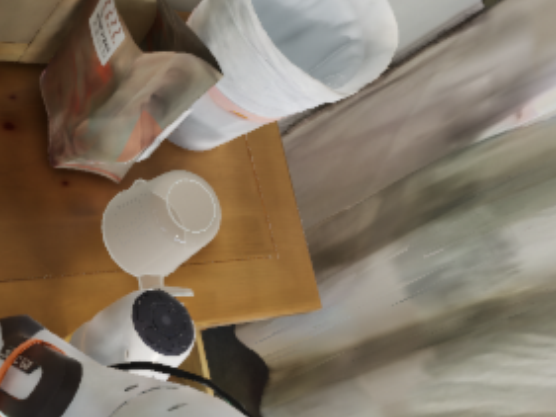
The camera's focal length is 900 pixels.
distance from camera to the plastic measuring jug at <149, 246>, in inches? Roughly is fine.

46 in

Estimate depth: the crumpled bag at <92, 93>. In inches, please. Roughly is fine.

43 in

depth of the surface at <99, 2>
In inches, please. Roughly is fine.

42 in

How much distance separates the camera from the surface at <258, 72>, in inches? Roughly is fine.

44 in

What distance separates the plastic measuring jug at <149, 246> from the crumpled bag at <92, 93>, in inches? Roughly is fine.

8 in

